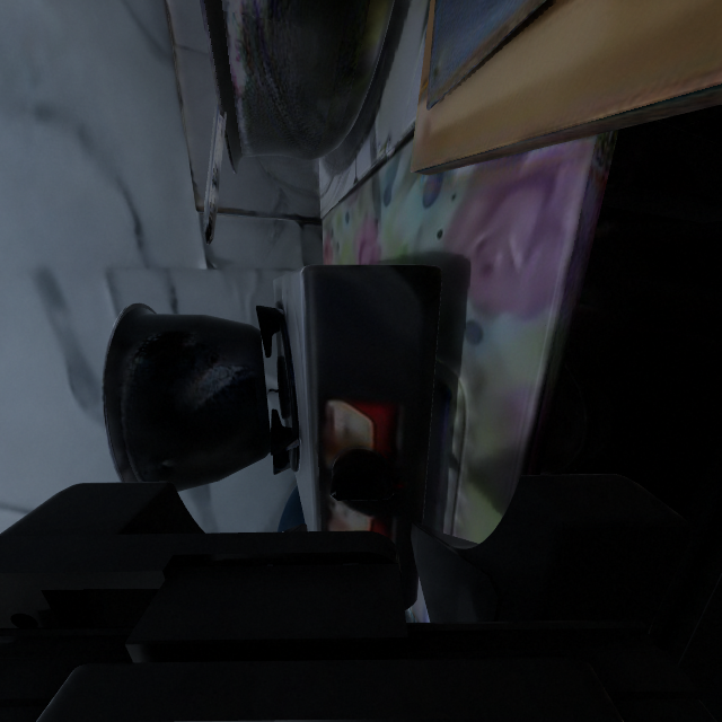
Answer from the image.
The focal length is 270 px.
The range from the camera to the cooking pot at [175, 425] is 235 mm.
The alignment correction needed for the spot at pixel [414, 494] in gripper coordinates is 39 mm right and 19 mm down.
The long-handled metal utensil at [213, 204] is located 248 mm from the end effector's fingertips.
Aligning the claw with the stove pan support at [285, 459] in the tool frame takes 103 mm left and 115 mm down.
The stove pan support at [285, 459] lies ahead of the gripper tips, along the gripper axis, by 205 mm.
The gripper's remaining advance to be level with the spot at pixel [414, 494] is 44 mm.
